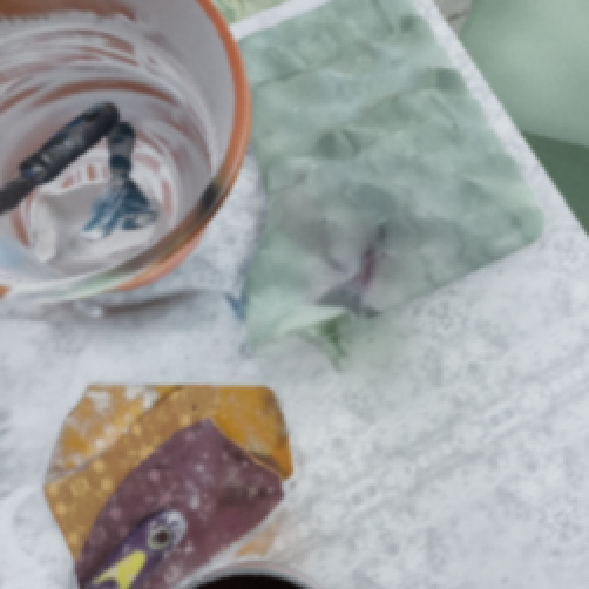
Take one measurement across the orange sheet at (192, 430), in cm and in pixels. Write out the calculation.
True size ≈ 20.9 cm
Edges: (42, 488), (279, 397)
Size in the image = √((279 - 42)² + (488 - 397)²) = 254 px
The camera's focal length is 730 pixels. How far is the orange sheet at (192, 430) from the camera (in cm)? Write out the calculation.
Distance from the camera = focal length · true size / size in the image = 730 · 20.9 / 254 = 60.1 cm
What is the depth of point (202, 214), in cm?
48.7
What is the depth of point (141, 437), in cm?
62.4
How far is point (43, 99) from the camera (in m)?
0.659
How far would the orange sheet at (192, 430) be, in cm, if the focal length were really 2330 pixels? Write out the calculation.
Distance from the camera = focal length · true size / size in the image = 2330 · 20.9 / 254 = 191.7 cm
